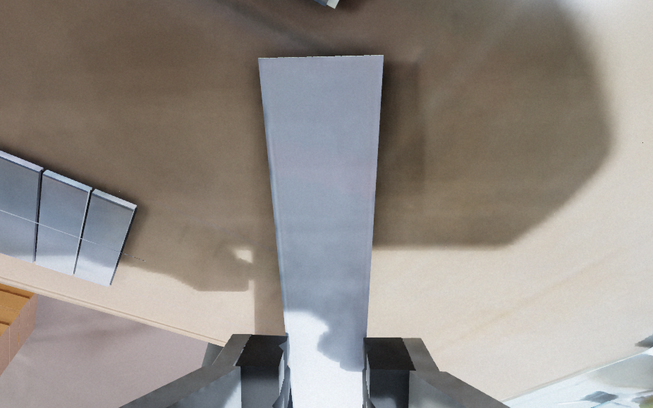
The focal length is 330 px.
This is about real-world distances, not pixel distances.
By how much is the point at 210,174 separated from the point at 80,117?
29 millimetres

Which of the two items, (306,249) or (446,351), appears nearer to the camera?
(306,249)

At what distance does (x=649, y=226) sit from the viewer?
0.089 metres

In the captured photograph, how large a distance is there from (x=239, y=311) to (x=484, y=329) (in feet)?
0.299

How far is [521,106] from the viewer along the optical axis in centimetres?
6.8

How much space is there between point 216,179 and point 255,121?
19 millimetres

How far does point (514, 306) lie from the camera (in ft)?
0.374

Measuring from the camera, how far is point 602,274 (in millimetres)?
103

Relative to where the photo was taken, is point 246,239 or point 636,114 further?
point 246,239

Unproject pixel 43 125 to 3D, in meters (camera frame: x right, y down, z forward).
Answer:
(-0.062, -0.017, 0.071)

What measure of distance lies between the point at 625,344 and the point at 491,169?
0.370ft

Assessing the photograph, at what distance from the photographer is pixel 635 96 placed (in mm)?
67

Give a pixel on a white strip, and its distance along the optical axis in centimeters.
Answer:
(332, 161), 6.3 centimeters

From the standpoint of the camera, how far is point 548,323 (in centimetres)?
12.1

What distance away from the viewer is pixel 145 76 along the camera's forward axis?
64 mm

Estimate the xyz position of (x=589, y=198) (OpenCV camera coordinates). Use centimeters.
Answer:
(6.5, -0.1, 8.3)

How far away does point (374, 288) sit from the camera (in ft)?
0.355

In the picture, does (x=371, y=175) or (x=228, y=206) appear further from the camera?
(x=228, y=206)
